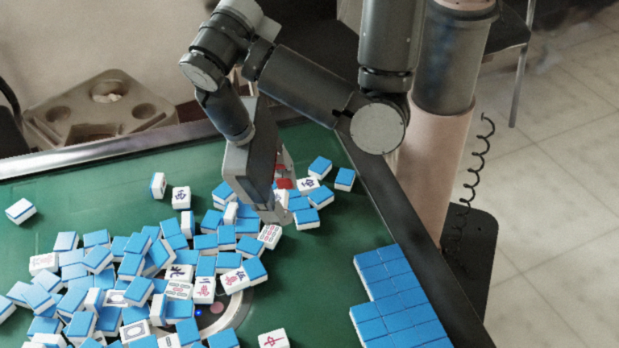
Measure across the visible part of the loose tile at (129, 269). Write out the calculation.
True size ≈ 5.0 cm
Edges: (126, 280), (136, 253)
Size in the image = sqrt((136 - 126)^2 + (280 - 253)^2) = 29 px
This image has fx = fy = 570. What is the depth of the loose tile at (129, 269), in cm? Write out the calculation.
Distance = focal length * true size / size in the image = 570 * 5.0 / 29 = 98.3 cm
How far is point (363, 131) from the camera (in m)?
0.746
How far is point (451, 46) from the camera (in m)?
1.169
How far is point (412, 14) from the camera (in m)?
0.712
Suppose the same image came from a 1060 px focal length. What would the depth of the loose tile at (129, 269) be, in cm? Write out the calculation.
Distance = focal length * true size / size in the image = 1060 * 5.0 / 29 = 182.8 cm
